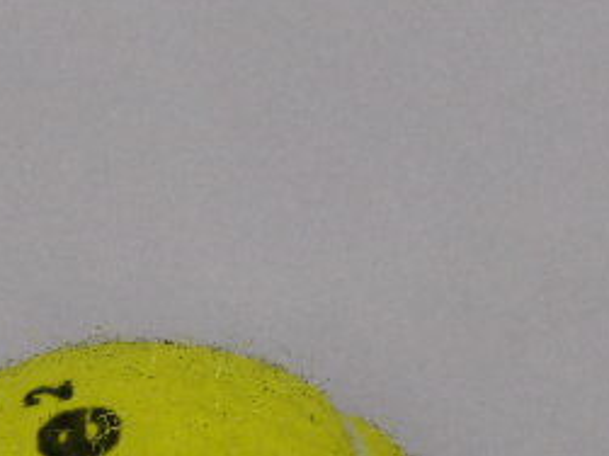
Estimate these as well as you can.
How far away from the viewer does the spot at pixel column 496, row 401 sit? Give it in mm. -> 160
How far away from the viewer does the spot at pixel column 129, row 287 sit? Give it in mm. -> 165
How far away from the viewer does the spot at pixel column 338, row 129 sit? Give it in mm. -> 187
How far away from the viewer does the spot at pixel column 270, row 294 sit? Give it in mm. -> 167
How far away from the viewer does the spot at pixel column 433, row 449 sit? Give it in mm. -> 155
